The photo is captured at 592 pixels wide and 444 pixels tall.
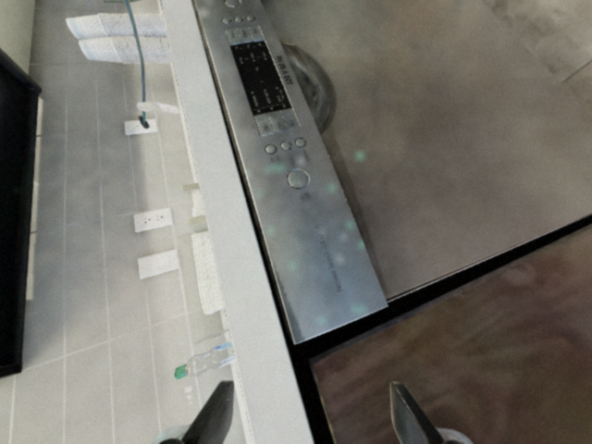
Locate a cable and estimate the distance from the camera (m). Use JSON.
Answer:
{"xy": [129, 7], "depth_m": 0.507}

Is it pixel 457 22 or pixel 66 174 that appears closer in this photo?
pixel 457 22

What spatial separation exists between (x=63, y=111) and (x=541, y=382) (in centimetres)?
150.7

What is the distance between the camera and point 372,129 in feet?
0.891

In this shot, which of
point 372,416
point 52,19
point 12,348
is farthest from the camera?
point 52,19

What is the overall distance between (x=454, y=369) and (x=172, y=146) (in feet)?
3.577

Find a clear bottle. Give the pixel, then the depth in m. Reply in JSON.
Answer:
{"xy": [202, 363], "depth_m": 0.567}

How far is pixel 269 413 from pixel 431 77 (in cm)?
50.4

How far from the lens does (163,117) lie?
0.962 m

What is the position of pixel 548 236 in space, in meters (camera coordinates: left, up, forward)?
(-0.409, -0.023, 0.306)

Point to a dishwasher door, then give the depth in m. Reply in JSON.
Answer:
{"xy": [437, 168], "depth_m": 0.266}

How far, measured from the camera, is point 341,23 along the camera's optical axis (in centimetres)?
35.6

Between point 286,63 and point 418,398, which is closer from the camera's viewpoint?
point 418,398

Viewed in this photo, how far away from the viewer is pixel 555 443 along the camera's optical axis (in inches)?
6.78

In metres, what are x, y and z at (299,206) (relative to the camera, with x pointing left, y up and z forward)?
(-0.005, 0.015, 0.206)

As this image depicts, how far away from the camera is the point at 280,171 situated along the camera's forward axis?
21.6 cm

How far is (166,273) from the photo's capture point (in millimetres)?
733

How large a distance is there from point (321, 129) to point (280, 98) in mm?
60

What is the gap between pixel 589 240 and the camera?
0.269 metres

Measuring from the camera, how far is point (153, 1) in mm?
1246
